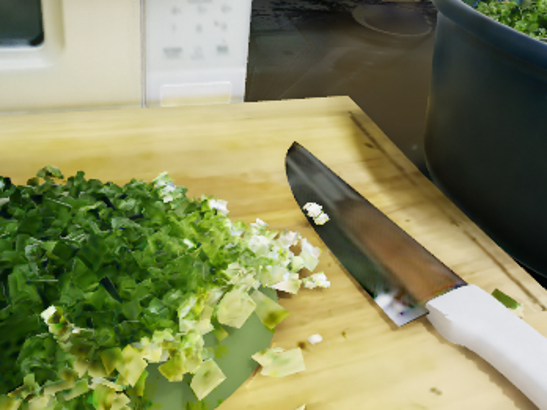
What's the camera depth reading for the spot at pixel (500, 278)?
around 0.344 m
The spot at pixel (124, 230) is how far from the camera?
around 0.287 m
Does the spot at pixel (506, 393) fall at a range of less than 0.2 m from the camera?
no
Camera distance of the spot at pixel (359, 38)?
around 0.739 m
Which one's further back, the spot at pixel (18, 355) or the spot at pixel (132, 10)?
the spot at pixel (132, 10)
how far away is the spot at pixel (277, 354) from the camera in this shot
around 0.286 m
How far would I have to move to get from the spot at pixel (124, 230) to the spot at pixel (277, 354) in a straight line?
around 0.086 m
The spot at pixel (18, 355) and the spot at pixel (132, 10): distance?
around 0.269 m
